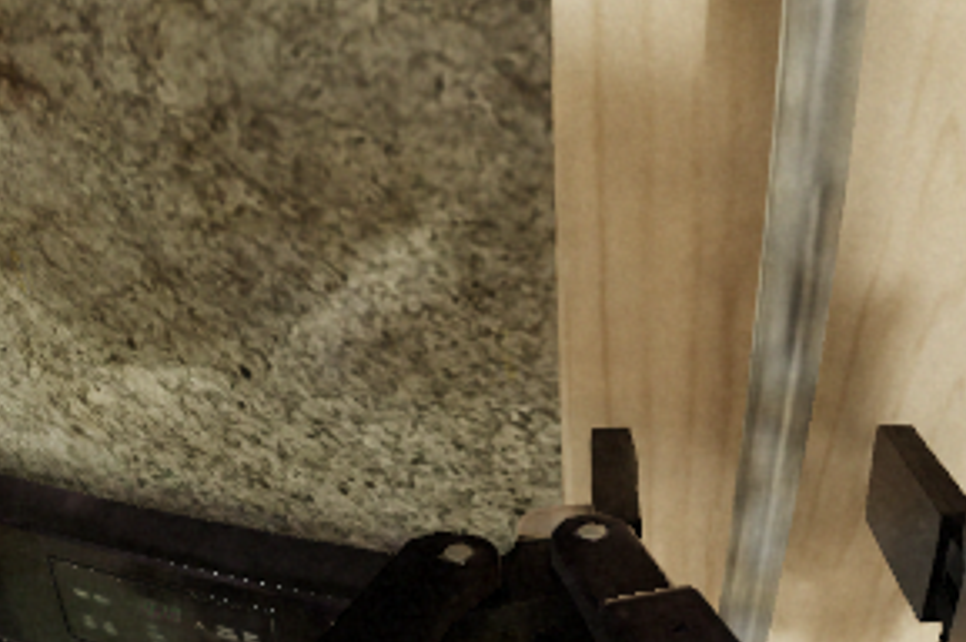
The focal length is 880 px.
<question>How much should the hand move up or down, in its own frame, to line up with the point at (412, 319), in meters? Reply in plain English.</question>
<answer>The TCP, moving up or down in the end effector's frame to center on the point at (412, 319), needs to go 0.076 m down.</answer>
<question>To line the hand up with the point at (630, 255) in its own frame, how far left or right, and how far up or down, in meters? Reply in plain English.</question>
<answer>To center the point at (630, 255) on the tool axis, the gripper moves 0.023 m to the left and 0.040 m up.</answer>
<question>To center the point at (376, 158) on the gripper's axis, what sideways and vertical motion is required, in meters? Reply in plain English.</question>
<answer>In the gripper frame, pointing the fingers straight at the point at (376, 158) calls for a shift of 0.159 m to the left and 0.029 m up.</answer>
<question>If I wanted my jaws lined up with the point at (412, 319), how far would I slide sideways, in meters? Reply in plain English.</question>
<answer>In the left-right direction, the point at (412, 319) is displaced from the claw by 0.148 m to the left.</answer>
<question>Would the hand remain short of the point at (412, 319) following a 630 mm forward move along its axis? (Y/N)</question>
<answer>N</answer>
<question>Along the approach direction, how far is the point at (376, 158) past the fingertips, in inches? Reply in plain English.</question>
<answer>The forward offset of the point at (376, 158) from the gripper's fingertips along the tool axis is 13.8 in.</answer>
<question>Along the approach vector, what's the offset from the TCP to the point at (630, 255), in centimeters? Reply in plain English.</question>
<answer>The remaining forward travel before the fingers are even with the point at (630, 255) is 1.1 cm.</answer>
